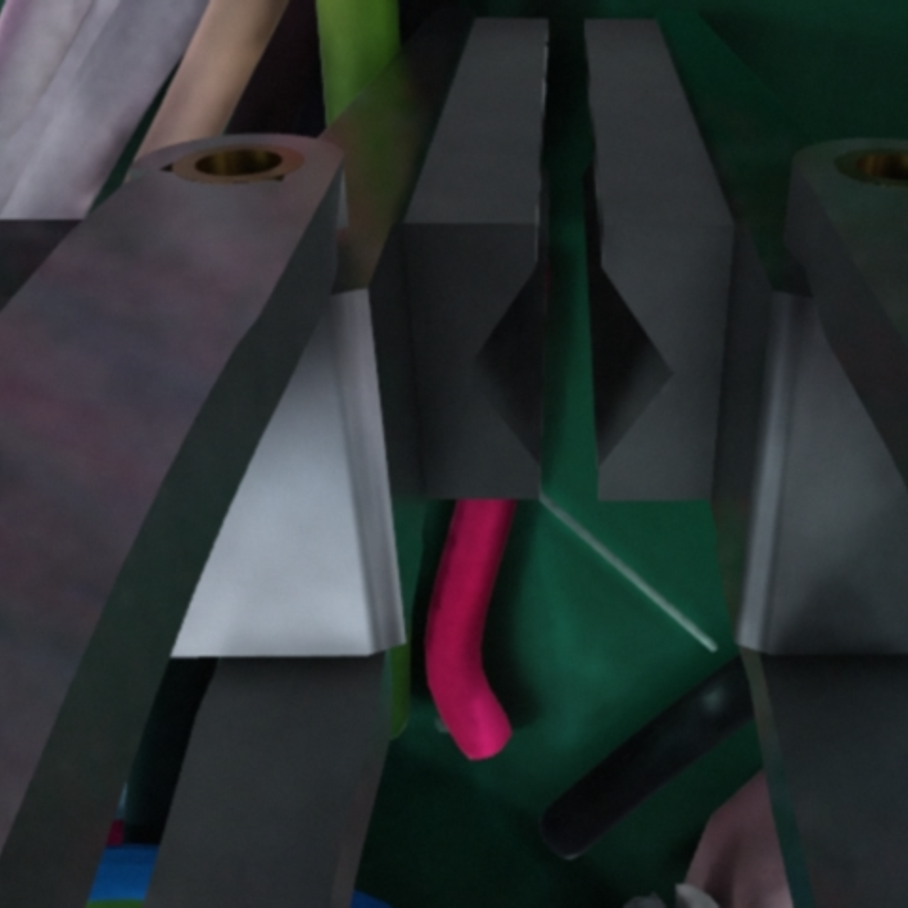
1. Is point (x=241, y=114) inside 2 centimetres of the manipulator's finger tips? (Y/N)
N.
